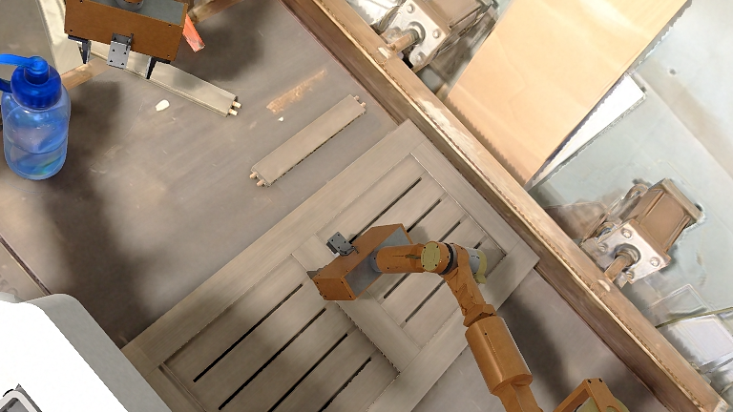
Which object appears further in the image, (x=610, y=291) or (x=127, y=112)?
(x=610, y=291)

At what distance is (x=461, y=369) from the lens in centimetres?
137.9

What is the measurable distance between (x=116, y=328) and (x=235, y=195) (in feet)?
1.039

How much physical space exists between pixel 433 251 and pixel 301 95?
0.553 meters

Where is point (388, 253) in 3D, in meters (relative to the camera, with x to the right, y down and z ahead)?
(0.035, 0.073, 1.163)

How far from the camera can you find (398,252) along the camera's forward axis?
1145 mm

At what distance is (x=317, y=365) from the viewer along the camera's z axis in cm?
127.9

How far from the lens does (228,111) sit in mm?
1415

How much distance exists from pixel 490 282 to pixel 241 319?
501 mm

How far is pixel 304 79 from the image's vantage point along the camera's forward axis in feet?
5.037

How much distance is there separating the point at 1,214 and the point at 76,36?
32.3 cm

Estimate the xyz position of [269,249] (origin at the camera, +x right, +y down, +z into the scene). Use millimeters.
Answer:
(-169, 76, 1312)

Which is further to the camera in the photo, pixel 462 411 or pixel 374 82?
pixel 374 82

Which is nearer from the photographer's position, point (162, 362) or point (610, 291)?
point (162, 362)

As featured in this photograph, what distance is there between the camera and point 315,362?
1264 mm

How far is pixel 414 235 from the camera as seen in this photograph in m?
1.450

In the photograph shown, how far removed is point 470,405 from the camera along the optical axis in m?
1.354
